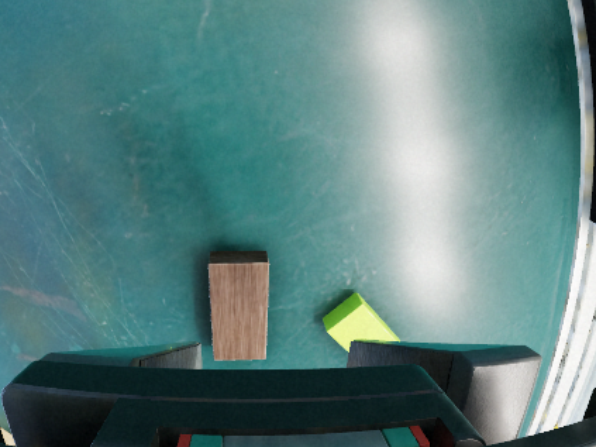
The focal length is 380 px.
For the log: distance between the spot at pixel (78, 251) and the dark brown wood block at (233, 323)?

Approximately 3.5 in

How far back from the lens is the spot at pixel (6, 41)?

Approximately 5.1 in

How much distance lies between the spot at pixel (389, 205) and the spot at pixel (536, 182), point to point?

Approximately 3.9 in

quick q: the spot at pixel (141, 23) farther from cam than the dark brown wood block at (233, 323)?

No

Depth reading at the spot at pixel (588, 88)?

Approximately 7.2 in

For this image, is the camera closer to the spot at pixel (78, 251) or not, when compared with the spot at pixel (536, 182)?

Yes

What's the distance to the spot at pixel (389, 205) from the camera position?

Approximately 7.5 in

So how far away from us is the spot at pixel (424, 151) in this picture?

Approximately 7.2 in

